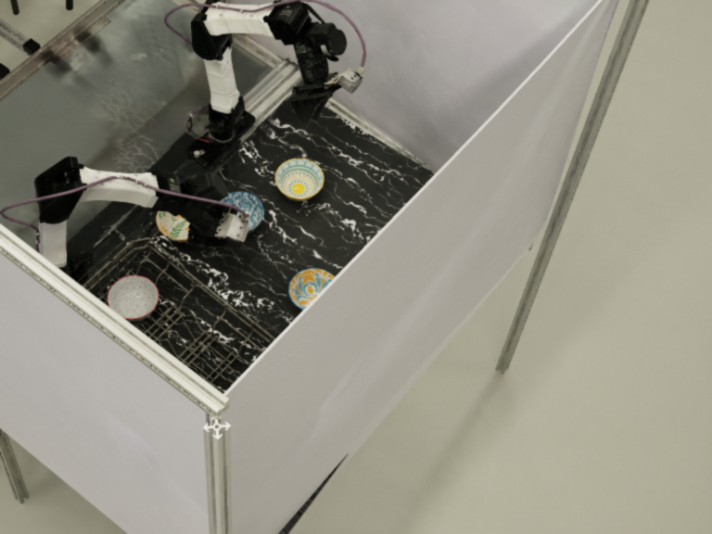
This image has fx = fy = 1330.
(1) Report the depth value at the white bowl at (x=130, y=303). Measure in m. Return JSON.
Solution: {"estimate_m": 3.13}
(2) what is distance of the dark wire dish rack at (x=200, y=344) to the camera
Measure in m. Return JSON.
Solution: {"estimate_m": 3.11}
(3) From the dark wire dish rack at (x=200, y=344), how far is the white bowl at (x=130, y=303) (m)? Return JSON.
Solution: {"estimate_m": 0.19}
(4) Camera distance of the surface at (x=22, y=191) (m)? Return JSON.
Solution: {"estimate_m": 3.31}
